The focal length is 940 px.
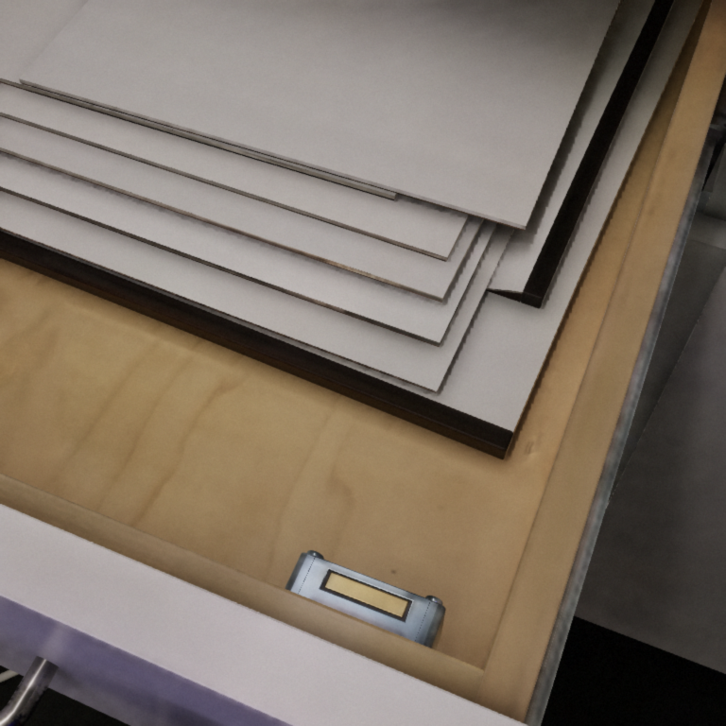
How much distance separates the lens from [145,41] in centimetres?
42.0

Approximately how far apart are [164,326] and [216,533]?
0.092 meters

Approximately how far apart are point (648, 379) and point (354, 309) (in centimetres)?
27.7

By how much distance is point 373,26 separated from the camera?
422 mm

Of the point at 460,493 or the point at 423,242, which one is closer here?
the point at 460,493

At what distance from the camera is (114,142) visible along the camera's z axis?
0.393 m

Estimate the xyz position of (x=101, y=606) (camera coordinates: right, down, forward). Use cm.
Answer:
(-5.7, 5.3, 20.5)

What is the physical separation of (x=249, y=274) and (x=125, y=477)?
3.54 inches

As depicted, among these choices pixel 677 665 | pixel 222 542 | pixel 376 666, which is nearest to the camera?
pixel 376 666

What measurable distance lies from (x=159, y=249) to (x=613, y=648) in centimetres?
79.5

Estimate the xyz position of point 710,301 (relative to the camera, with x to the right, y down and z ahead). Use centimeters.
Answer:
(18.0, -3.2, 48.7)

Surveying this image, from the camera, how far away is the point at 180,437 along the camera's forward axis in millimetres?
345

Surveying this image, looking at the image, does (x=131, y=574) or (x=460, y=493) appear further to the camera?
(x=460, y=493)

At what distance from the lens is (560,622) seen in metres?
0.268

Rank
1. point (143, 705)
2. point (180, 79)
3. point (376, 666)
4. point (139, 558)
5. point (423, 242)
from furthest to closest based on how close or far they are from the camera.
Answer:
1. point (180, 79)
2. point (423, 242)
3. point (143, 705)
4. point (139, 558)
5. point (376, 666)

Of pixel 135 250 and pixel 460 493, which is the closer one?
pixel 460 493

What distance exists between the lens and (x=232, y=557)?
32.0 centimetres

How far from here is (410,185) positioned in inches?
14.54

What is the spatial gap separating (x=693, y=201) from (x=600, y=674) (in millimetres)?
754

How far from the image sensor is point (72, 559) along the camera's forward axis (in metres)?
0.211

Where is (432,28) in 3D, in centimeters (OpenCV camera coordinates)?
(3.1, -15.0, 42.1)

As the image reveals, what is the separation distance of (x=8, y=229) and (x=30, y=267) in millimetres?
18

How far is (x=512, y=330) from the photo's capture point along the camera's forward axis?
35.7 centimetres
